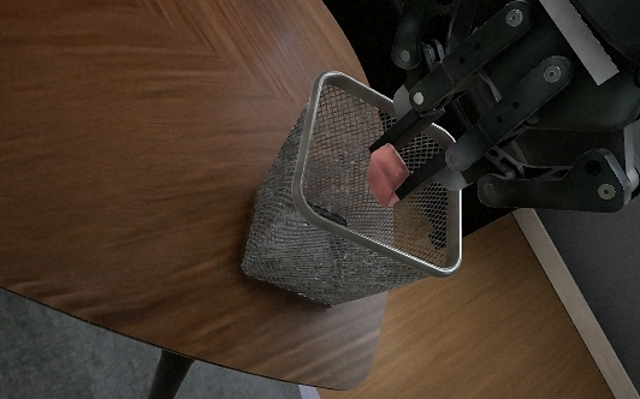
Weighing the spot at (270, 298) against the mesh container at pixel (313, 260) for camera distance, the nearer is the mesh container at pixel (313, 260).
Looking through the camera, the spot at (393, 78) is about 173.8cm away.
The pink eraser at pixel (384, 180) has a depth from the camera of 28.3cm.
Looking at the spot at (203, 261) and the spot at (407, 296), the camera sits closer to the spot at (203, 261).
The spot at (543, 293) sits 199.3cm from the camera.
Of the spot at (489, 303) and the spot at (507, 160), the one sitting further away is the spot at (489, 303).
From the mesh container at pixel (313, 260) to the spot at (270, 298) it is 6.4cm.
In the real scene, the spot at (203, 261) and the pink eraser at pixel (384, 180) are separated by 12.7cm, point to point.
